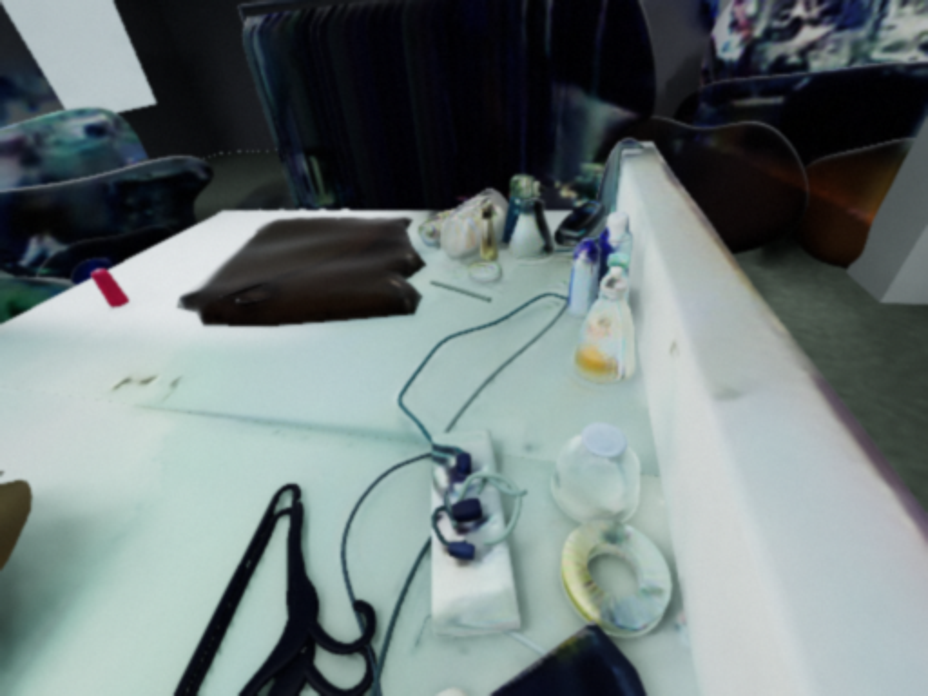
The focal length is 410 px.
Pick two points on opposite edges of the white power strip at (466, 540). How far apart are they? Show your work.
Real span ≈ 26.3 cm
Endpoints: (455, 431), (477, 634)
Span in the image = √((477 − 455)² + (634 − 431)²) = 204 px
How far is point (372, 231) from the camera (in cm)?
135.6
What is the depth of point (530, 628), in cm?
44.6
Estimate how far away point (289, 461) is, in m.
0.659
